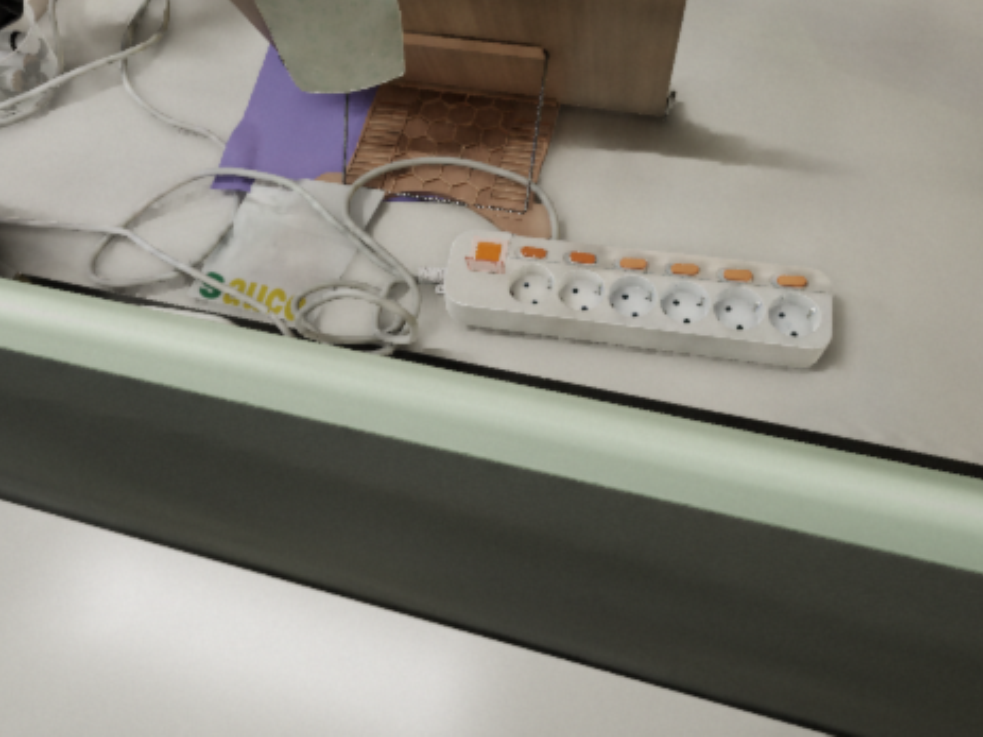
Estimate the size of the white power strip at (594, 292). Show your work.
True size ≈ 34.0 cm
Edge pixels: (418, 272), (832, 320)
Apparent size = √((832 - 418)² + (320 - 272)²) = 417 px
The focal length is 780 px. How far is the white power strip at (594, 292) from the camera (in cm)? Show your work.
Depth = focal length · true size / apparent size = 780 · 34.0 / 417 = 63.6 cm
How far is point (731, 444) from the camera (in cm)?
21.5
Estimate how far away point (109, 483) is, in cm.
45.7
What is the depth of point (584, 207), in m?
0.736
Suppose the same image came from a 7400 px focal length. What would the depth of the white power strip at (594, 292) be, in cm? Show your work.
Depth = focal length · true size / apparent size = 7400 · 34.0 / 417 = 603.4 cm
